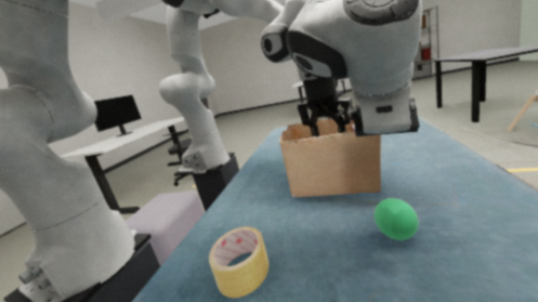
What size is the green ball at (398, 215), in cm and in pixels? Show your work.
Physical size ≈ 6.3 cm
Edge pixels: (382, 232), (409, 205)
Apparent size = sqrt((409 - 382)^2 + (232 - 205)^2) = 38 px
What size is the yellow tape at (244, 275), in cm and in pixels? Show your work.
Physical size ≈ 8.7 cm
Edge pixels: (212, 271), (266, 253)
Apparent size = sqrt((266 - 212)^2 + (271 - 253)^2) = 57 px
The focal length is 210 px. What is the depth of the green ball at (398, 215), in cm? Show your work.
Distance = focal length * physical size / apparent size = 210 * 6.3 / 38 = 34.8 cm
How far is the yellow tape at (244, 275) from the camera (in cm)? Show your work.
Distance = focal length * physical size / apparent size = 210 * 8.7 / 57 = 32.1 cm
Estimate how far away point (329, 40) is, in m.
0.265
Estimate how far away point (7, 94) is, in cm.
33.7
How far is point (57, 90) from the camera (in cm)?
38.3
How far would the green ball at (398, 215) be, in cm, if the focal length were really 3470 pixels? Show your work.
Distance = focal length * physical size / apparent size = 3470 * 6.3 / 38 = 575.3 cm
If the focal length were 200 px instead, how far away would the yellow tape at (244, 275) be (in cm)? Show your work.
Distance = focal length * physical size / apparent size = 200 * 8.7 / 57 = 30.5 cm
